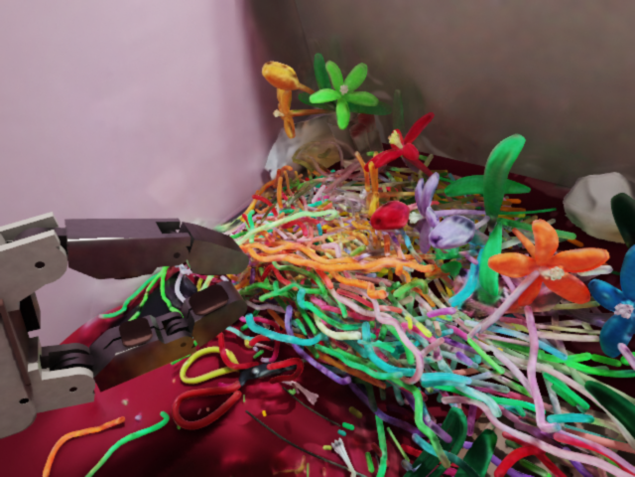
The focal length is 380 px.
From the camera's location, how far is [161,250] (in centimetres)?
26.6

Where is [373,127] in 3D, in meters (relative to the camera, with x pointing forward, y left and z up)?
(0.616, -0.092, 0.181)

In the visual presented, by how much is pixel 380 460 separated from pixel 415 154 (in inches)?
11.64

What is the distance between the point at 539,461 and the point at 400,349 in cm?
13.7

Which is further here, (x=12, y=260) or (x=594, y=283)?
(x=594, y=283)

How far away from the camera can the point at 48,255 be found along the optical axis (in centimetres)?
22.8

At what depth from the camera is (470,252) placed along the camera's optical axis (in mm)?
412

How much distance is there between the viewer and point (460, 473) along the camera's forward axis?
30.0cm

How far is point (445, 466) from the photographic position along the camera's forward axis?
11.34 inches

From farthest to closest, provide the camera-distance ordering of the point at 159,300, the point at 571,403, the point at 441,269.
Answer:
the point at 159,300 → the point at 441,269 → the point at 571,403

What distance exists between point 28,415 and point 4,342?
0.222 ft

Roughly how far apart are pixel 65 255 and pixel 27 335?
0.299 feet

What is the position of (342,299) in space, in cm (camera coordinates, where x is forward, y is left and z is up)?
(35.9, -2.4, -5.8)

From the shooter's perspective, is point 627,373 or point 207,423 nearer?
point 627,373

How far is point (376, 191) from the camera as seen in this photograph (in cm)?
46.4

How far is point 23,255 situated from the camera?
221 millimetres

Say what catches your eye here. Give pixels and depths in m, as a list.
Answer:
- green leaves (502,161): 0.354 m
- orange flower (545,249): 0.318 m
- potted flowers (328,103): 0.584 m
- purple flower (442,238): 0.350 m
- short turquoise strand (248,321): 0.373 m

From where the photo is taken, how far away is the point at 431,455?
31.8cm
